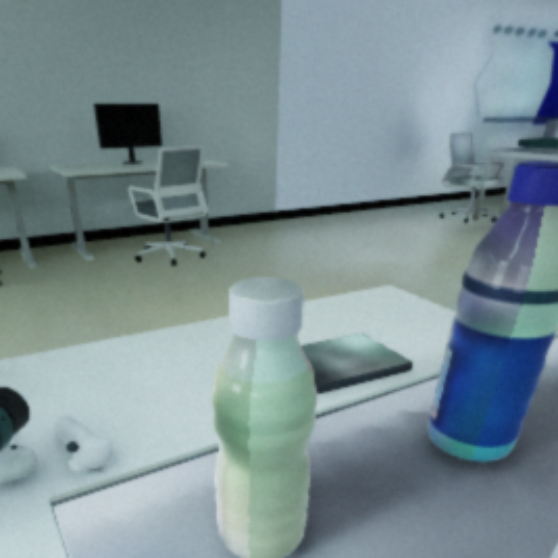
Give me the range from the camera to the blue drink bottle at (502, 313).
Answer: 36.1 cm
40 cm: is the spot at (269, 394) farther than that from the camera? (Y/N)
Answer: N
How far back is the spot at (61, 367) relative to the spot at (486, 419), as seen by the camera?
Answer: 52.1 cm
